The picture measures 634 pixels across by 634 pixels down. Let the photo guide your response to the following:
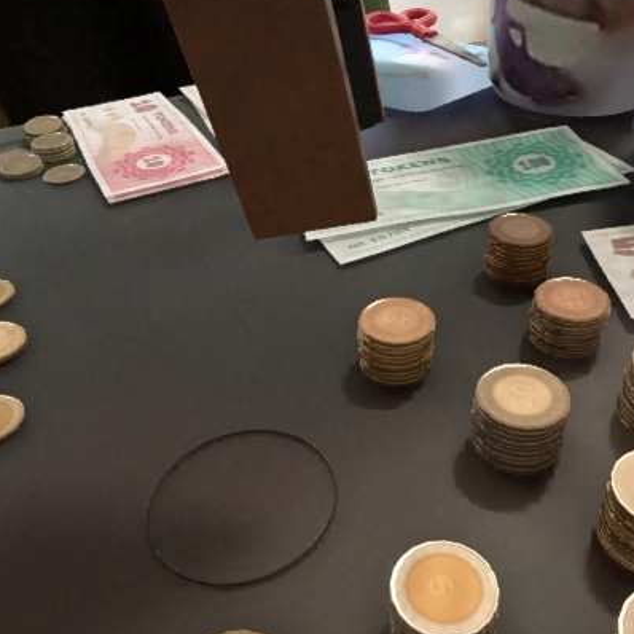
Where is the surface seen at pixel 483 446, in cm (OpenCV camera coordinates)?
(5.1, 4.0, 21.6)

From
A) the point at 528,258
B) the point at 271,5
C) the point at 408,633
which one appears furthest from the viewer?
the point at 528,258

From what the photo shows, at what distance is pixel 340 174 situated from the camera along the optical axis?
0.460 feet

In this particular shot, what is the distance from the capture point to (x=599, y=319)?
0.802 feet

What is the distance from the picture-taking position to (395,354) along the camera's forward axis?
0.241 m

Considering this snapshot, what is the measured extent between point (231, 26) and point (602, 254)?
0.224 m

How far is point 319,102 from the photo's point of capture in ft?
0.428

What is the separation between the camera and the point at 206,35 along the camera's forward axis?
0.407 ft

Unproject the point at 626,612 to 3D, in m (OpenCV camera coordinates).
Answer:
(0.068, 0.064, 0.153)

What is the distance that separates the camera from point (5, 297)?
309 mm

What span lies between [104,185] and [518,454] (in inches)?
10.55

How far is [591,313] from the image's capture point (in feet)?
0.807

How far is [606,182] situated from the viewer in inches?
13.77

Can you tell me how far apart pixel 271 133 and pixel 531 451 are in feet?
0.414

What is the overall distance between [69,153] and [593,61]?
1.011 ft

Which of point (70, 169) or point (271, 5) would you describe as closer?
point (271, 5)

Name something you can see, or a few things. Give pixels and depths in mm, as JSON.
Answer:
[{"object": "green note", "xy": [407, 190], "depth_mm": 358}, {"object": "red note", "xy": [125, 144], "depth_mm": 424}, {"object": "stacked coin", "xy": [520, 399], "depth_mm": 211}]

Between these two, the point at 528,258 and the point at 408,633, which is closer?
the point at 408,633
